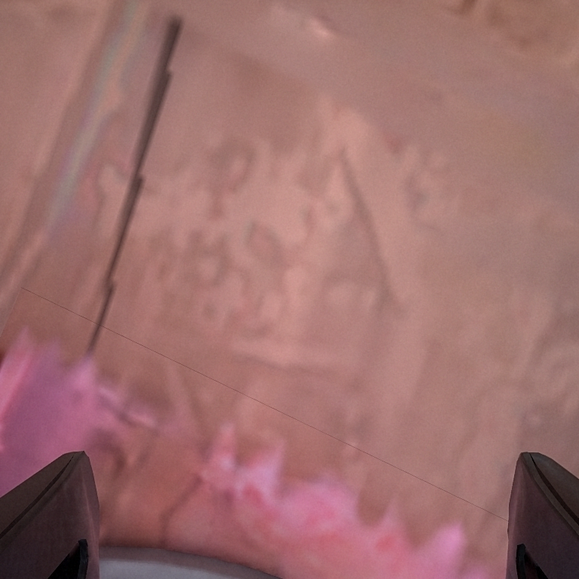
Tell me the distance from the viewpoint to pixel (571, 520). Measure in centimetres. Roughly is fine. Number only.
8
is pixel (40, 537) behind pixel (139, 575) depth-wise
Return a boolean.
false
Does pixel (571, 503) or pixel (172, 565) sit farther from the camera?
pixel (172, 565)
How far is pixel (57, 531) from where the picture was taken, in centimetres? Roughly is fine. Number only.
8
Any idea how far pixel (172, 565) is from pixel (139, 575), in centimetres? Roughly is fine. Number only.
1
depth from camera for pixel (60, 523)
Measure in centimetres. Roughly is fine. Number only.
9
